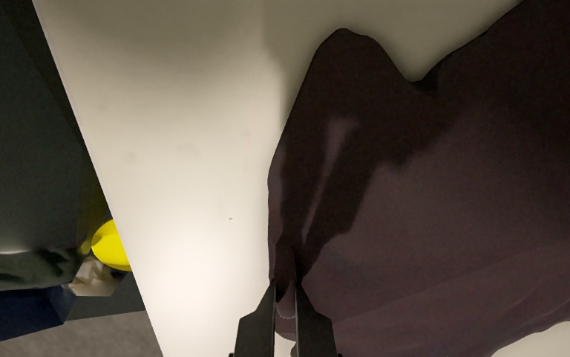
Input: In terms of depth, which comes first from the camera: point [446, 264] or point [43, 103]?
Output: Point [446, 264]
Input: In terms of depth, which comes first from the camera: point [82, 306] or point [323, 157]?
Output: Point [323, 157]
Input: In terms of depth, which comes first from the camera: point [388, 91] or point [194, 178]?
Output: Point [388, 91]
